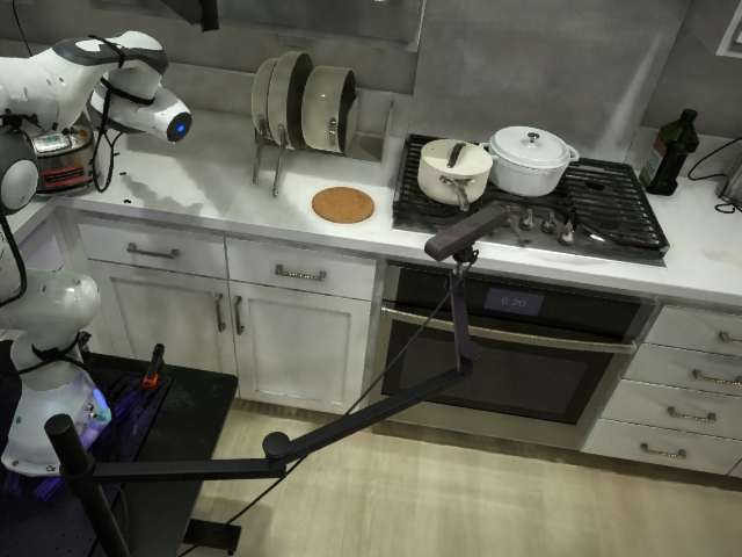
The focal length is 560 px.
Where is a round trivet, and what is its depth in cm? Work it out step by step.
Location: (343, 212)
Edges: (312, 205), (374, 205)
Size in the image = 374 - 312 = 62 px
True size ~ 18.2 cm
Depth = focal length * true size / size in the image = 560 * 18.2 / 62 = 164.4 cm
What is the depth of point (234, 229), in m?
1.567
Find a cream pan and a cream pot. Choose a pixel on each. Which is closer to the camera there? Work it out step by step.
Cream pan: at (297, 67), depth ~ 186.6 cm
Cream pot: at (470, 186), depth ~ 156.1 cm
Compare the depths: 156.1 < 186.6
Closer to the camera: cream pot
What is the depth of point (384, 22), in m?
1.220
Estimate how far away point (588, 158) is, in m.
1.982
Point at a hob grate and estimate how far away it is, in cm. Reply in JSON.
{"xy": [420, 139], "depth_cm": 193.6}
